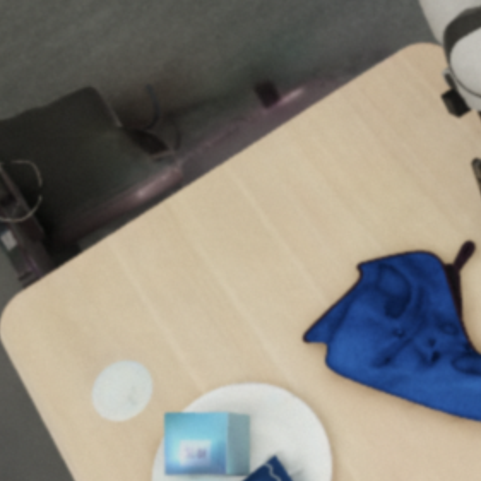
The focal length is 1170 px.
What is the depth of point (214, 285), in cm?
146.5
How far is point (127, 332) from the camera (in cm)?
144.7
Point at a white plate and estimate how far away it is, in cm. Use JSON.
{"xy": [278, 427], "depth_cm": 135.0}
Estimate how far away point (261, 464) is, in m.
1.334
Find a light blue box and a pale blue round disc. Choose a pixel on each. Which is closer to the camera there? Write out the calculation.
Light blue box: at (192, 456), depth ≈ 126.9 cm
Pale blue round disc: at (115, 403), depth ≈ 140.0 cm
Depths: 126.9 < 140.0
Answer: light blue box
